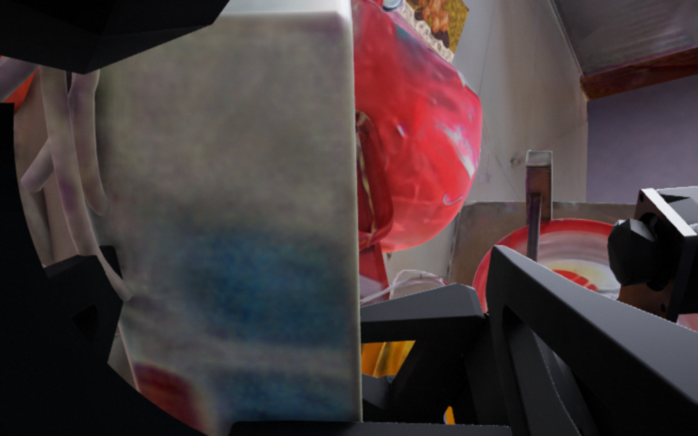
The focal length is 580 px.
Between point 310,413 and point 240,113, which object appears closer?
point 240,113

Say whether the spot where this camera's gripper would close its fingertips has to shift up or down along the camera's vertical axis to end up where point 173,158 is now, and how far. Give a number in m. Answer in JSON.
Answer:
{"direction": "up", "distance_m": 0.024}

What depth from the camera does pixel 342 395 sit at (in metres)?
0.154

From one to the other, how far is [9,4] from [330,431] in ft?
0.501

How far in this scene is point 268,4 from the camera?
115mm

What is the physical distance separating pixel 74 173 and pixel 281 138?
0.129 feet

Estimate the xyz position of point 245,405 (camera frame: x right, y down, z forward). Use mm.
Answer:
(-28, 51, 157)

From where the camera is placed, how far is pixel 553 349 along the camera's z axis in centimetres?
9.6

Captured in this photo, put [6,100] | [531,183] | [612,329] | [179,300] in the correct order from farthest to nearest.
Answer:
[531,183] → [6,100] → [179,300] → [612,329]

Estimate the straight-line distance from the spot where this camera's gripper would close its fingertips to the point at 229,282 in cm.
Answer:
1.8

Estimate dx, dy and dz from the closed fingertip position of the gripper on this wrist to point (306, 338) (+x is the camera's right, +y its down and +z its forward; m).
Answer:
(0.000, 0.018, 0.008)

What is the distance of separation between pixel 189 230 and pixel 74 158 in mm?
30

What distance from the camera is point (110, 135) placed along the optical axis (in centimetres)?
11.9

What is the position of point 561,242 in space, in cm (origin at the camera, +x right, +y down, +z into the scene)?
(39.9, 4.5, 109.8)

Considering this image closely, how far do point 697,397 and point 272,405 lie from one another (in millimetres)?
116

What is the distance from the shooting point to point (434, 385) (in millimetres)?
212

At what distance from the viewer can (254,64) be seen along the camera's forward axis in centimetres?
11.1

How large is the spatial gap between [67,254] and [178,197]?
1.461 feet

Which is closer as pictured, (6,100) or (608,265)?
(6,100)

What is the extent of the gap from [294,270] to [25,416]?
0.388 ft

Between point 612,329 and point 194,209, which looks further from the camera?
point 194,209

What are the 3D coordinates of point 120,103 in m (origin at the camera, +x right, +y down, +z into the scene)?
(-0.045, -0.023, 0.116)

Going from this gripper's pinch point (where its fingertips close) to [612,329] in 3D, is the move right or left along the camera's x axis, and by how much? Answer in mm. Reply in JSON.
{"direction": "right", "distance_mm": 47}

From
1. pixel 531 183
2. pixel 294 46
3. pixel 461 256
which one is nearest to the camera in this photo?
pixel 294 46

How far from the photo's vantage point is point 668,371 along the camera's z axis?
0.221 feet

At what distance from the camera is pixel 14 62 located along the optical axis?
0.088 metres

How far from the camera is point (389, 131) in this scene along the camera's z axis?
1.954 ft
